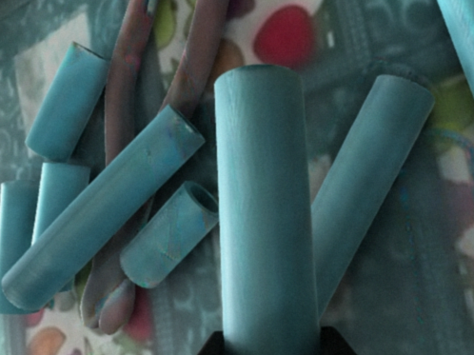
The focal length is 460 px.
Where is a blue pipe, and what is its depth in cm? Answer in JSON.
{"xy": [253, 289], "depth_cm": 9.2}
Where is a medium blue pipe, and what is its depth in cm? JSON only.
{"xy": [405, 105], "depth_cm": 14.5}
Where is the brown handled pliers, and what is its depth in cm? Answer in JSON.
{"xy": [129, 42], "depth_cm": 21.1}
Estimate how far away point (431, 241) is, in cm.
15.8
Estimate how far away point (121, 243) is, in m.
0.203
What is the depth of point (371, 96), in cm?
15.2
